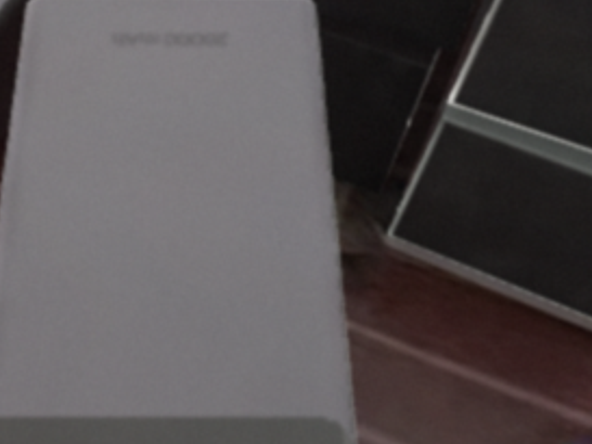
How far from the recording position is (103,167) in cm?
11.6

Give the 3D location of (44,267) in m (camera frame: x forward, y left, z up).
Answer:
(0.108, 0.036, -0.007)

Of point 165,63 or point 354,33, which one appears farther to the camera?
point 354,33

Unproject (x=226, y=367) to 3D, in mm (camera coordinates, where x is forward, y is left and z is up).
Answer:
(105, 9, -19)

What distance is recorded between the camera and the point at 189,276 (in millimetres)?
110

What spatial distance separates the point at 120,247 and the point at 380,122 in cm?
14.3

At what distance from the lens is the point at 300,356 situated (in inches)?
4.23

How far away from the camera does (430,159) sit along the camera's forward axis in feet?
0.730

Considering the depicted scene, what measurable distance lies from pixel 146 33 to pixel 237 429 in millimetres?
66

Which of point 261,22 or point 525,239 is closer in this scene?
point 261,22

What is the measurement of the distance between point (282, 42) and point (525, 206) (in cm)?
11.8

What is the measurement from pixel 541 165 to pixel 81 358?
0.141 m

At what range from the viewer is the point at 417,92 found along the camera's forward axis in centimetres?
22.1

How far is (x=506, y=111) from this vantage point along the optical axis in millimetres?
200

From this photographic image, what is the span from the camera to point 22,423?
0.325ft

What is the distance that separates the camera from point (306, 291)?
111 mm
